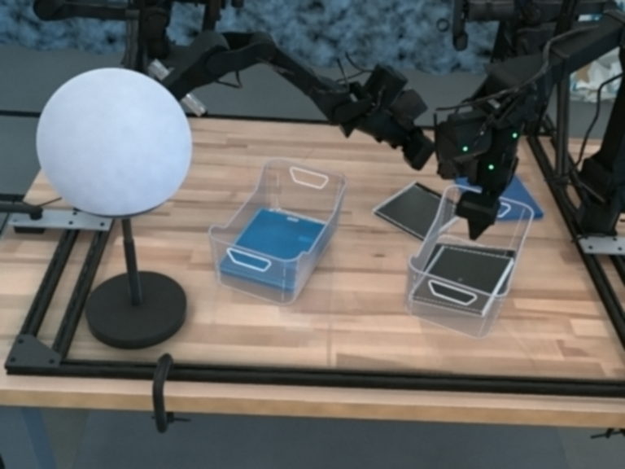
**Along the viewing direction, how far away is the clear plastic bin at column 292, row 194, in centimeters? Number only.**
130.5

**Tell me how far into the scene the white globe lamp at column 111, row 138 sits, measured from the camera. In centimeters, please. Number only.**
81.3

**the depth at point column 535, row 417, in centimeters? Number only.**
101.7

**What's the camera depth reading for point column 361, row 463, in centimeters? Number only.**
154.4

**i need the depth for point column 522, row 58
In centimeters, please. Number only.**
100.9

